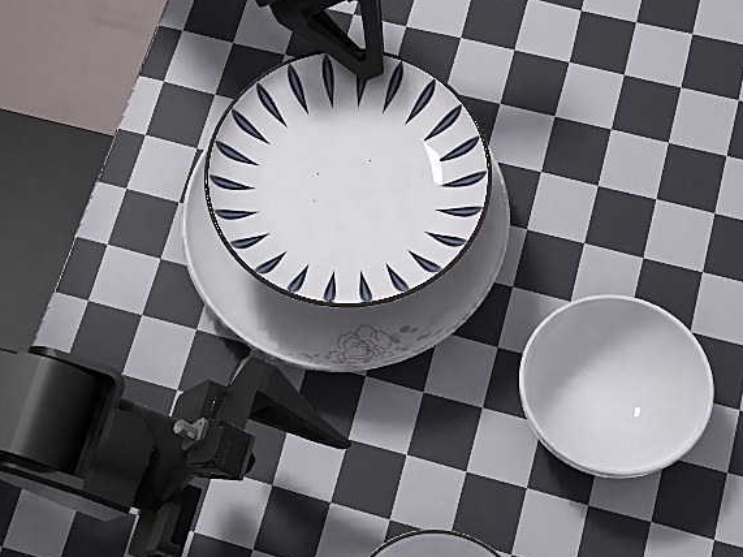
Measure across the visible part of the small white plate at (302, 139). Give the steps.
Physical span ≈ 17.9 cm
Opposite edges: (204, 179), (491, 179)
Span in the image = 491 − 204 = 287 px
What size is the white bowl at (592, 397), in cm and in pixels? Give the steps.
Physical span ≈ 11.6 cm
Opposite edges: (519, 385), (713, 385)
Span in the image = 713 − 519 = 194 px
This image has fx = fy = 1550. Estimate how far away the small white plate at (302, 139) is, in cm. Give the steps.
Distance = focal length × physical span / span in the image = 1550 × 17.9 / 287 = 96.7 cm
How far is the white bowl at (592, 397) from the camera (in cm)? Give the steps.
Distance = focal length × physical span / span in the image = 1550 × 11.6 / 194 = 92.7 cm
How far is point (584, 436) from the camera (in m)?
0.994
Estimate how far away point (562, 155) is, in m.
1.077
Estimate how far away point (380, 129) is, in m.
1.002
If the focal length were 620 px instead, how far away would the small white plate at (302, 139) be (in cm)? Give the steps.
Distance = focal length × physical span / span in the image = 620 × 17.9 / 287 = 38.7 cm
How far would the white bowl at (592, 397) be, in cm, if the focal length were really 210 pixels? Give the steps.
Distance = focal length × physical span / span in the image = 210 × 11.6 / 194 = 12.6 cm
